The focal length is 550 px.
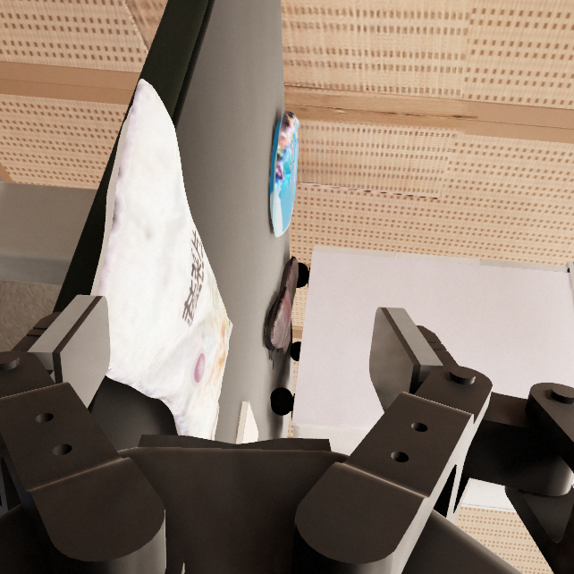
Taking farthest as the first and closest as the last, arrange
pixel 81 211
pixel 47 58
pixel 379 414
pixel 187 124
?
pixel 47 58, pixel 379 414, pixel 81 211, pixel 187 124

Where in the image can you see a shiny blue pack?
(279,173)

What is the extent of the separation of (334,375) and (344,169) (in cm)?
43.6

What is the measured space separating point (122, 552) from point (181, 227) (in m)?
0.18

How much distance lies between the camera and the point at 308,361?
3.214 ft

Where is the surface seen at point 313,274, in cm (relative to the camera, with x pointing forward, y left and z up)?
(109.2, -5.3, 2.4)

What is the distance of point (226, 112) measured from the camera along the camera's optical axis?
41.4 cm

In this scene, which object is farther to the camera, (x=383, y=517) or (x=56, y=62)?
(x=56, y=62)

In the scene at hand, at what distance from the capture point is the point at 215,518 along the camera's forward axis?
0.07m

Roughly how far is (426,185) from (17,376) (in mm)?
1127

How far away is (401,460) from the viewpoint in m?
0.08

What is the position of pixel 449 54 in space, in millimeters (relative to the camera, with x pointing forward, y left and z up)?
(926, -270, 386)

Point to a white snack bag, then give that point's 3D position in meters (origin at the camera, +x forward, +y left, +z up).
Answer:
[170,261], at (0.216, 0.046, 0.010)

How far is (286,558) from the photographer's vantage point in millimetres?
64

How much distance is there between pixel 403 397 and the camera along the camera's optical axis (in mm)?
92

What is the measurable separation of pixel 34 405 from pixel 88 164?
4.040 ft

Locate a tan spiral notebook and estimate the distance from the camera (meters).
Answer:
(250, 431), 0.659 meters

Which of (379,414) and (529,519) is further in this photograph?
(379,414)

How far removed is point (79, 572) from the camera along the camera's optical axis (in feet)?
0.18

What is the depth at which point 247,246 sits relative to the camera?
56.4 cm
